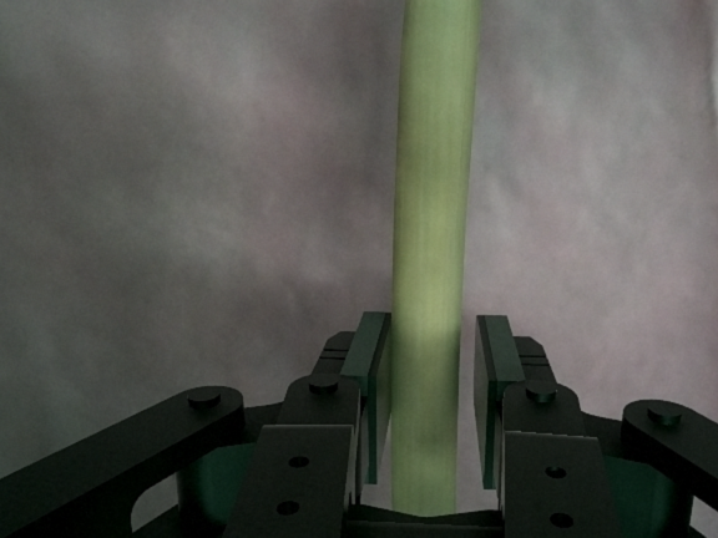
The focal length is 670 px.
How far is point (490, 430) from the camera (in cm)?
12.0
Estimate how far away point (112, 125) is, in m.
0.190
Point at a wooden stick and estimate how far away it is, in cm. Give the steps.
Pixel: (420, 279)
Edge pixels: (392, 255), (463, 259)
Size in pixels = √((463 − 392)² + (259 − 255)²) = 71 px
Physical size ≈ 1.5 cm
Depth = focal length × physical size / size in pixels = 670 × 1.5 / 71 = 14.2 cm
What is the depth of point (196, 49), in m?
0.182
